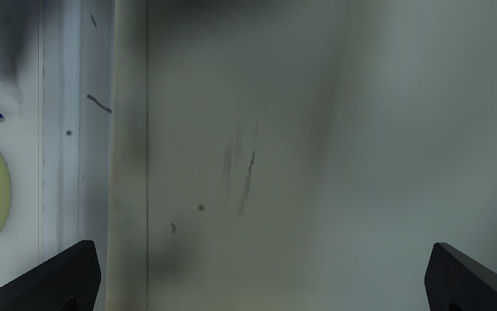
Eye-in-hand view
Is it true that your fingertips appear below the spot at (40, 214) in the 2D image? Yes
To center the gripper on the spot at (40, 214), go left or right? Left
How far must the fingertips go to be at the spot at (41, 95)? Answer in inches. 6 in
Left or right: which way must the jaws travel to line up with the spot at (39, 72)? Left
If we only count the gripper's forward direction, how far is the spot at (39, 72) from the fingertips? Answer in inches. 5 in
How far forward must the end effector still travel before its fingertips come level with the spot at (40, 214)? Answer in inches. 4 in
